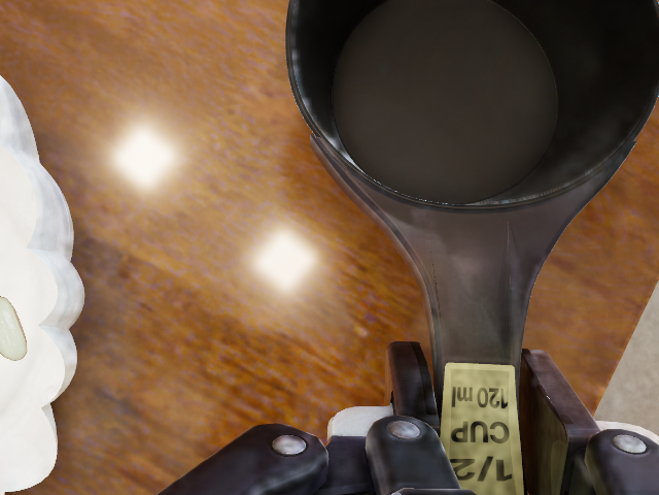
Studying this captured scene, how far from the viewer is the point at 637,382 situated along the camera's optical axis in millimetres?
1001

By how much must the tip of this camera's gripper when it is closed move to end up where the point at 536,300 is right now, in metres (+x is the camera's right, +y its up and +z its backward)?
(0.031, 0.014, -0.059)

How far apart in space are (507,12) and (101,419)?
0.512 ft

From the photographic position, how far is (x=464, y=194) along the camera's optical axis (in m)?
0.195

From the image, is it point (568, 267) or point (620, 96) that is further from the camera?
point (568, 267)

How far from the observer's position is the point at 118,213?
8.68 inches

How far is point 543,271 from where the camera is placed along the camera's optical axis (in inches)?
8.93

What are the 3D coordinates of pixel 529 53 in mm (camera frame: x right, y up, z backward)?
(53, 51, -204)

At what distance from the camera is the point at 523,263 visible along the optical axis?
6.02 inches

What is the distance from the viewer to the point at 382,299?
222 mm

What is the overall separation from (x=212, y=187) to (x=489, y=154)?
0.262 feet

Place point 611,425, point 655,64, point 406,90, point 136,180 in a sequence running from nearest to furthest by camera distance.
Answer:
1. point 611,425
2. point 655,64
3. point 406,90
4. point 136,180

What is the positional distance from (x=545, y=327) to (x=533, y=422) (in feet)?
0.265

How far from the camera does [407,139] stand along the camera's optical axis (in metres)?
0.198

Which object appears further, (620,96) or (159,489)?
(159,489)

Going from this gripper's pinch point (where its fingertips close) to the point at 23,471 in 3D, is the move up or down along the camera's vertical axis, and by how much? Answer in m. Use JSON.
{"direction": "down", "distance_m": 0.020}

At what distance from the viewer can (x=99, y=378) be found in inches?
8.41

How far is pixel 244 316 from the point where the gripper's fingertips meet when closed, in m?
0.075

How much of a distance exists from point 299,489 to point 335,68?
4.87 inches

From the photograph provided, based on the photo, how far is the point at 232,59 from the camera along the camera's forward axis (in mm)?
230

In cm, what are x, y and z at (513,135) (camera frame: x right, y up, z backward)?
(4.7, 2.9, -19.8)

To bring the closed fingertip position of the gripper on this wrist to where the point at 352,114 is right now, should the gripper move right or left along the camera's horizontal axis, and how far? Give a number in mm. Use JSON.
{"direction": "left", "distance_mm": 23}

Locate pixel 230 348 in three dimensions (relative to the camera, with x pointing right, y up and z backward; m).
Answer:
(-0.028, -0.028, -0.217)

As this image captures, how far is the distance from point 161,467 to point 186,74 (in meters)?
0.113

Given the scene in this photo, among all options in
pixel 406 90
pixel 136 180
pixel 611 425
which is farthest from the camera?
pixel 136 180

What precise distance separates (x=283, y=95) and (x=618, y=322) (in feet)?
0.392
